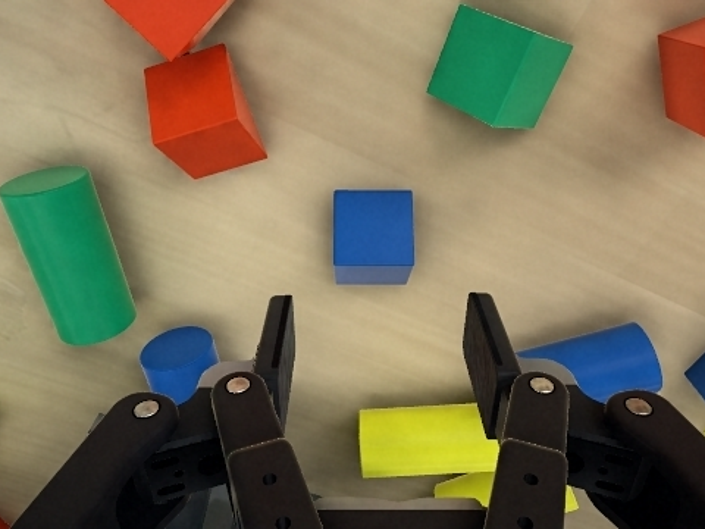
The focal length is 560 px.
lens-to-point column 19, row 224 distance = 7 in
distance from camera to the blue block located at column 388, row 234 = 8 in
the green cylinder block located at column 77, row 303 depth (from camera) = 8 in
camera depth of point column 404, row 221 = 8 in
